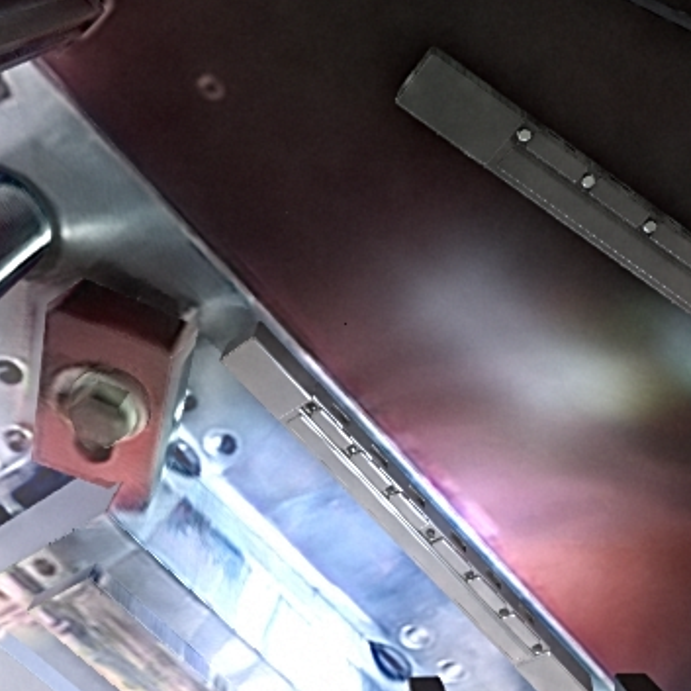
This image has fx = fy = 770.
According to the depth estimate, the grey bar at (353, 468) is 0.299 m from the camera.
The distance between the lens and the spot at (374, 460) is 0.298 m.
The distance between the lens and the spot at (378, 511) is 0.309 m.
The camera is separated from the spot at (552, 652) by 0.338 m.
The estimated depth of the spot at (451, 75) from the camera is 0.210 m.
